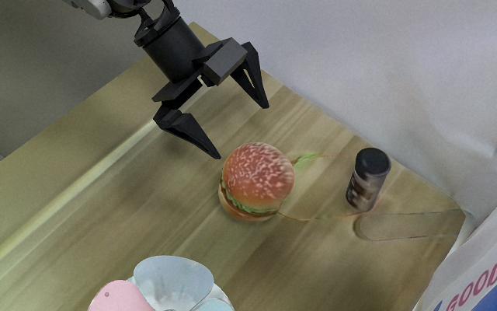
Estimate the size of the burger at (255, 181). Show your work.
True span ≈ 10.9 cm
Edge pixels: (236, 219), (273, 146)
Span in pixels = sqrt((273 - 236)^2 + (219 - 146)^2) = 82 px
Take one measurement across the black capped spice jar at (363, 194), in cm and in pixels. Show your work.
True span ≈ 4.2 cm
Edge pixels: (347, 189), (376, 199)
Span in pixels = sqrt((376 - 347)^2 + (199 - 189)^2) = 31 px
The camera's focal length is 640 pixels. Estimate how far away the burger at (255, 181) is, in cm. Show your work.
Depth = focal length * true span / span in pixels = 640 * 10.9 / 82 = 85.1 cm
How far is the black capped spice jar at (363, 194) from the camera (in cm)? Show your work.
Depth = focal length * true span / span in pixels = 640 * 4.2 / 31 = 86.7 cm
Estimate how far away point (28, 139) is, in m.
1.767
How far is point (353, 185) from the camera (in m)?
0.851
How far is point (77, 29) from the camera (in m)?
2.009
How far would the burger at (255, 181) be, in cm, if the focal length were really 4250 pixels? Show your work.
Depth = focal length * true span / span in pixels = 4250 * 10.9 / 82 = 564.9 cm
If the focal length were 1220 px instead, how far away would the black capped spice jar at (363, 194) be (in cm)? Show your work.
Depth = focal length * true span / span in pixels = 1220 * 4.2 / 31 = 165.3 cm
